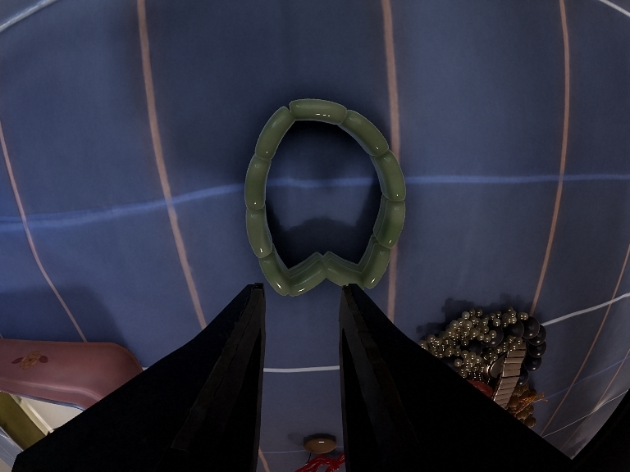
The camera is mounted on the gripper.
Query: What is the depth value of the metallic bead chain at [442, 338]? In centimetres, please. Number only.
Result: 15
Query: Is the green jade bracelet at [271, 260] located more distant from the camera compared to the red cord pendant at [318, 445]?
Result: No
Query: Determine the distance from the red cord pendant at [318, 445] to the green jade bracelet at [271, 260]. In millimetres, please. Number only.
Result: 159
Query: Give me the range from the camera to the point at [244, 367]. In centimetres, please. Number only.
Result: 6
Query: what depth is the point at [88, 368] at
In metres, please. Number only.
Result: 0.13
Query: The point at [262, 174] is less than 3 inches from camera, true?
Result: No
